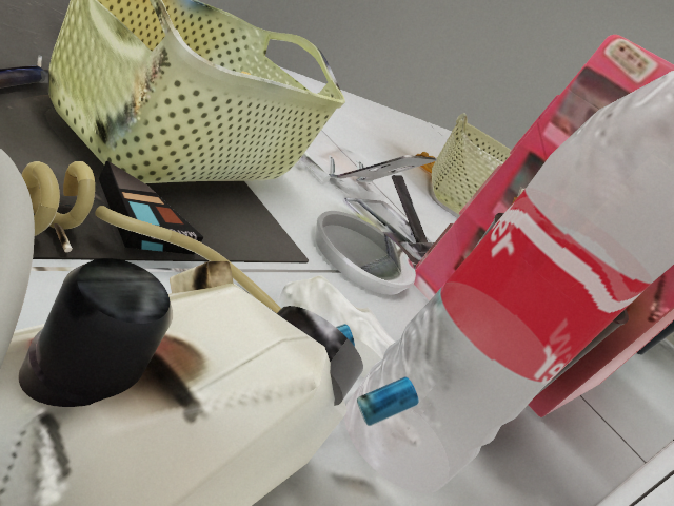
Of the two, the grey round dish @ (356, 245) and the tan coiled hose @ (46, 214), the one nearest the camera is the tan coiled hose.
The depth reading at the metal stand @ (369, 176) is fifty-four centimetres.
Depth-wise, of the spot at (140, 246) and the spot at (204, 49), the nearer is the spot at (140, 246).
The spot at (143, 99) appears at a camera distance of thirty centimetres.
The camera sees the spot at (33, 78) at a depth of thirty-six centimetres.
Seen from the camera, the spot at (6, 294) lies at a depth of twelve centimetres.
